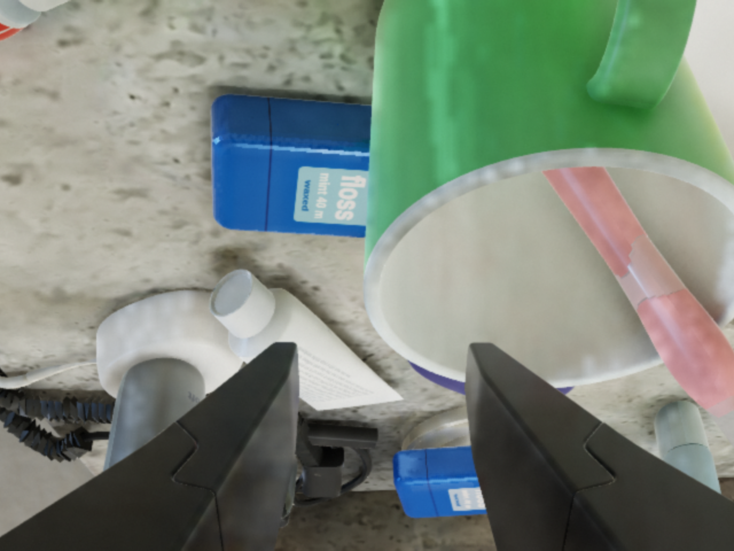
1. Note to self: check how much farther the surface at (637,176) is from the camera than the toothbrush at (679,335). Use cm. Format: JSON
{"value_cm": 3.7}
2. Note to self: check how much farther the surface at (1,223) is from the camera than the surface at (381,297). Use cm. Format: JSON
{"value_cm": 11.1}
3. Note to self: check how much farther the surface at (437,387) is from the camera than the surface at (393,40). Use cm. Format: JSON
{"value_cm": 18.4}
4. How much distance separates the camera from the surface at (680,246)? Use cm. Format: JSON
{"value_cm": 18.9}
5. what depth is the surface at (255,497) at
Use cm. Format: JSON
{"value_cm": 11.0}
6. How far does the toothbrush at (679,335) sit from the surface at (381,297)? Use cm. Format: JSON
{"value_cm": 6.0}
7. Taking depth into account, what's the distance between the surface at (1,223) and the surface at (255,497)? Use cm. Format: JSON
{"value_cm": 21.0}
